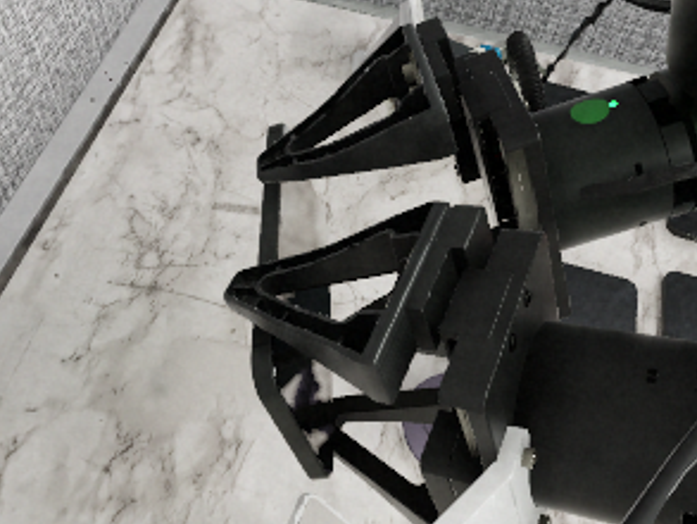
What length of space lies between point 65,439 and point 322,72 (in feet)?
1.38

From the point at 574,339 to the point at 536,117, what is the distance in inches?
4.31

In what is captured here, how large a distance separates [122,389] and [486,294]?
393 millimetres

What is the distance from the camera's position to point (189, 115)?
70.0 cm

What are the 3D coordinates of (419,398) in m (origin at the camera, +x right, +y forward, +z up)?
(0.028, 0.301, -0.054)

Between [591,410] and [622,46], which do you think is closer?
[591,410]

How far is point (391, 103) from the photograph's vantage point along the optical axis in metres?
0.39

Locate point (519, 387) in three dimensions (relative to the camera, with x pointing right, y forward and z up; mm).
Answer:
(49, 216, -36)

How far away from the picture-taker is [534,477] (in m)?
0.21

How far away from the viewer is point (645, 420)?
0.20 metres

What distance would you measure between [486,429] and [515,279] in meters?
0.04

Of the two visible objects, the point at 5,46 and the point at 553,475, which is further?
the point at 5,46

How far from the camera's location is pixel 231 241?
24.52 inches

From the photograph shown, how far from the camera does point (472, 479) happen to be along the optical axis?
0.721 ft

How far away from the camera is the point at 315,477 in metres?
0.27

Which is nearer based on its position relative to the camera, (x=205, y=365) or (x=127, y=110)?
(x=205, y=365)

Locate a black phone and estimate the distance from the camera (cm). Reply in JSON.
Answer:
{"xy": [284, 389], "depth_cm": 24.4}

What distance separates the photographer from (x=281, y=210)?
0.962ft
